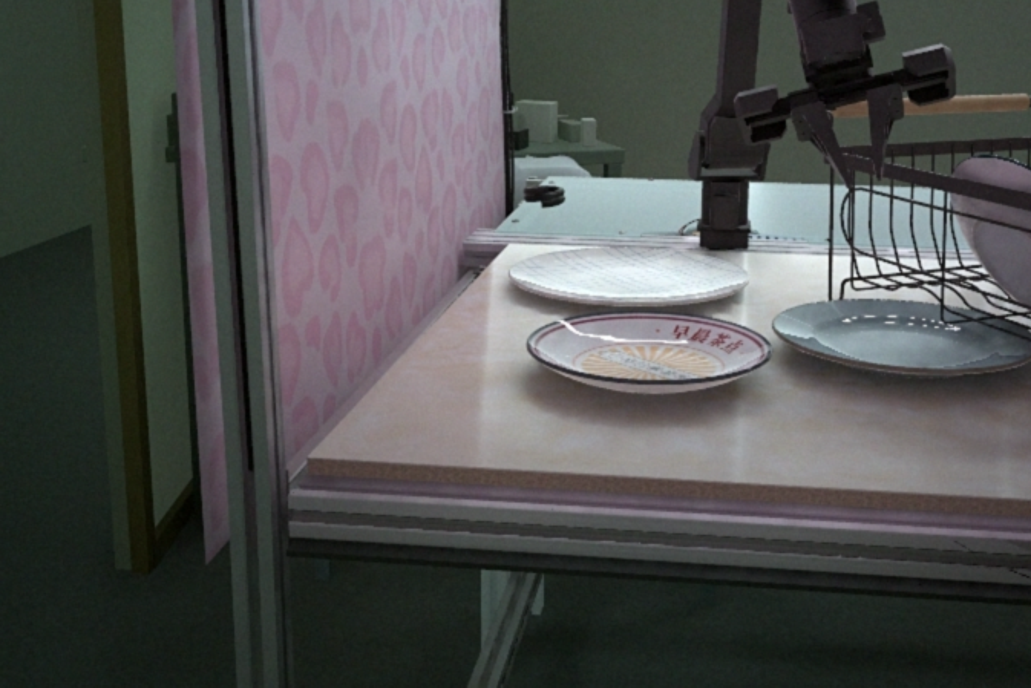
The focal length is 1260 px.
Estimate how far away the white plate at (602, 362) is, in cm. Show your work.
Real size ≈ 19.6 cm
Opposite edges: (528, 352), (771, 352)
Size in pixels = 771 − 528 = 243 px
Depth = focal length × real size ÷ size in pixels = 1260 × 19.6 ÷ 243 = 101.6 cm
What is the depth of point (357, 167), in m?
1.141
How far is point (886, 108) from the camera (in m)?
1.062
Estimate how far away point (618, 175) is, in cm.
258.0
